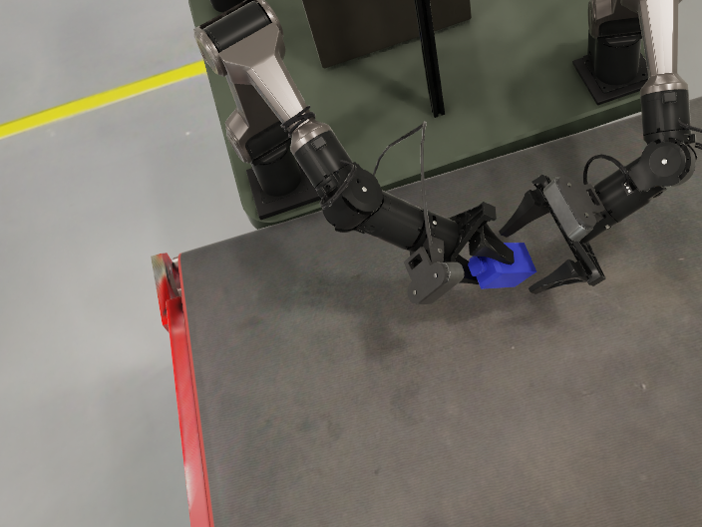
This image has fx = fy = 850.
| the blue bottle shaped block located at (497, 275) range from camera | 110 cm |
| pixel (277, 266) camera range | 137 cm |
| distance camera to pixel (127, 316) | 237 cm |
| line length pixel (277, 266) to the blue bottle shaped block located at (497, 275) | 41 cm |
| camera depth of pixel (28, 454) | 221 cm |
